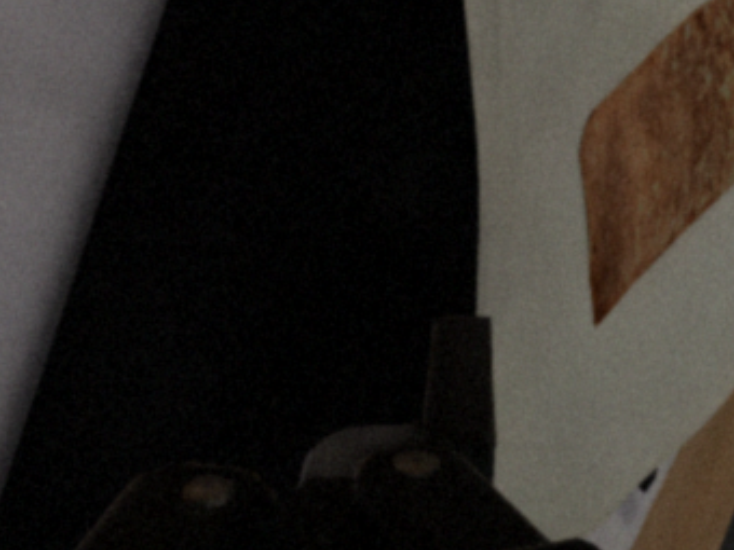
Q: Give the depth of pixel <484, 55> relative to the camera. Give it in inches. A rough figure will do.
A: 8
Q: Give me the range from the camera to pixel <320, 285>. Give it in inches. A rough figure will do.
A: 10
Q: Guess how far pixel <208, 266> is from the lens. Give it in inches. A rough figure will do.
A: 10
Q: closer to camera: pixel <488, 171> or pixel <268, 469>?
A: pixel <488, 171>
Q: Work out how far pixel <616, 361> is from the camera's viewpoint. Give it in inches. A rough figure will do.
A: 11
